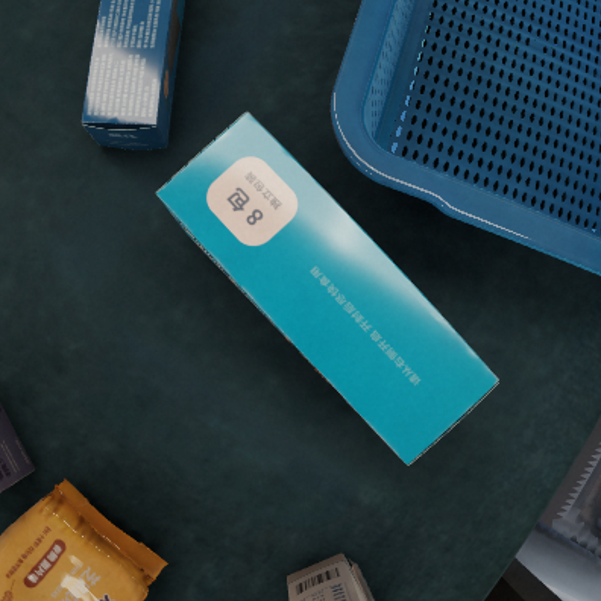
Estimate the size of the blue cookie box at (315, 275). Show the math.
True size ≈ 16.0 cm
Edge pixels: (199, 152), (456, 423)
Apparent size = √((456 - 199)² + (423 - 152)²) = 373 px
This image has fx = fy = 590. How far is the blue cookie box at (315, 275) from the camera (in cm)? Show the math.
Depth = focal length · true size / apparent size = 590 · 16.0 / 373 = 25.3 cm
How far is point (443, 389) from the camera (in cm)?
24.2
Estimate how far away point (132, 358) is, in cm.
37.6
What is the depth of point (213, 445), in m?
0.37
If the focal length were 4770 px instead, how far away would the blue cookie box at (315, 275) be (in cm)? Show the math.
Depth = focal length · true size / apparent size = 4770 · 16.0 / 373 = 204.6 cm
